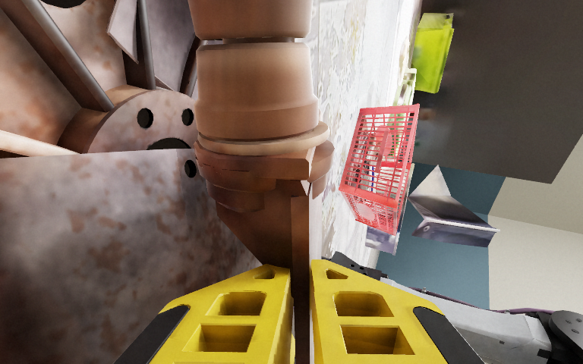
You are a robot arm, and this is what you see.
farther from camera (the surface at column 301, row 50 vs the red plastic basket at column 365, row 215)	red plastic basket at column 365, row 215
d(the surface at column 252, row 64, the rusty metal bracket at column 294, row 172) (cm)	3
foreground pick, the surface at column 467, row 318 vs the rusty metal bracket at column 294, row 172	rusty metal bracket at column 294, row 172
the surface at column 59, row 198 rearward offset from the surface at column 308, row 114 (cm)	4
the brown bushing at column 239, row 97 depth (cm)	7
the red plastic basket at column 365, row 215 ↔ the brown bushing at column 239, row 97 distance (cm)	92
